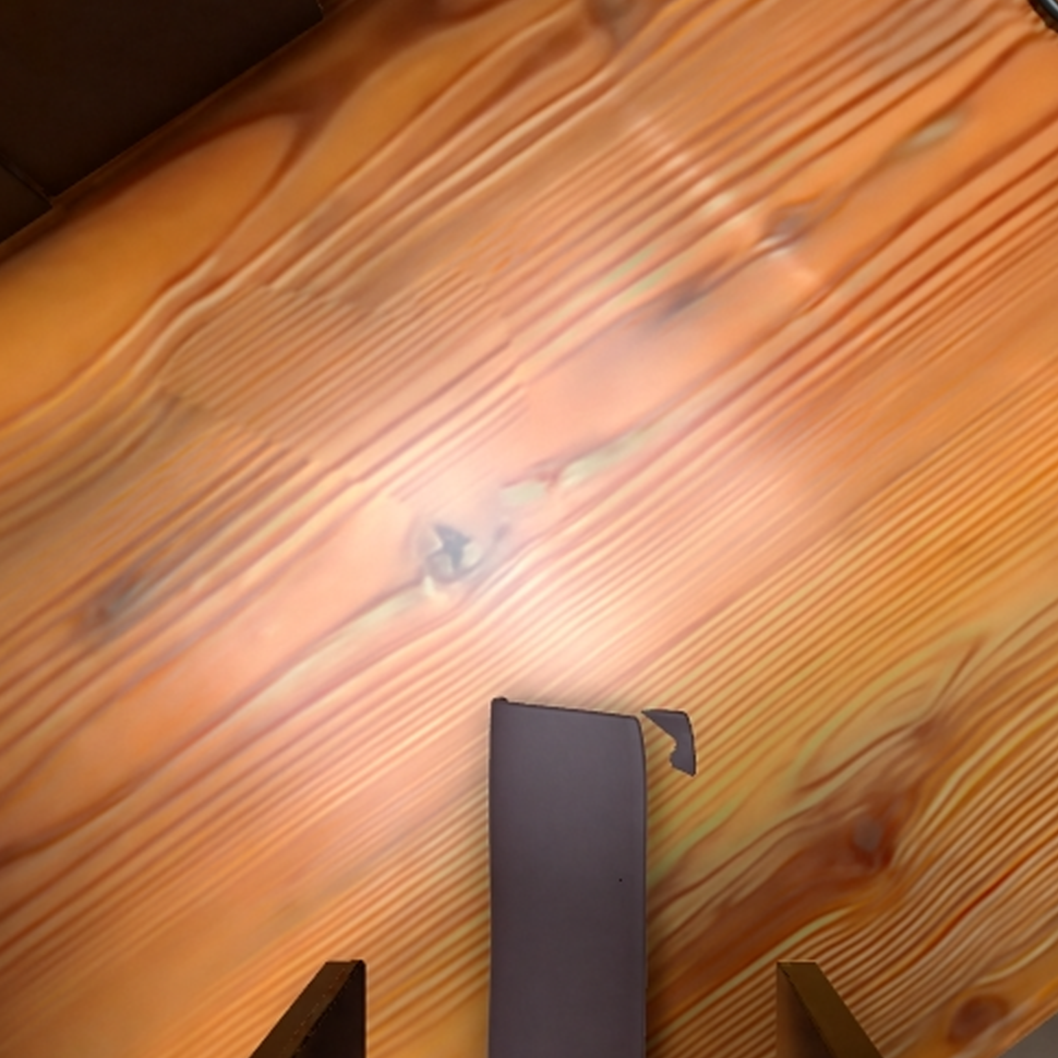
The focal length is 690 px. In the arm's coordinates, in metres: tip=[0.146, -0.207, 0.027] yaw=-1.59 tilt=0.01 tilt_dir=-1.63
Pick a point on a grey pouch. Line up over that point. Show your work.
Grey pouch: at (568, 1030)
Where the gripper would land: (571, 890)
Gap right in the image ≈ 0.000 m
Gap up in the image ≈ -0.038 m
Image right, in the arm's axes = (cos(yaw), sin(yaw)) = (cos(-1.59), sin(-1.59)) = (-0.019, -1.000)
Image up, in the arm's axes = (-sin(yaw), cos(yaw)) = (1.000, -0.019)
Move = gap right * image right + gap up * image up = 0.000 * (-0.019, -1.000) + (-0.038) * (1.000, -0.019) = (-0.038, 0.001) m
Goal = tip + move = (0.146, -0.207) + (-0.038, 0.001) = (0.108, -0.206) m
Distance to move = sqrt((-0.038)^2 + 0.001^2) = 0.038 m
Already lined up (within 0.02 m)? 0.038 >= 0.02, so no
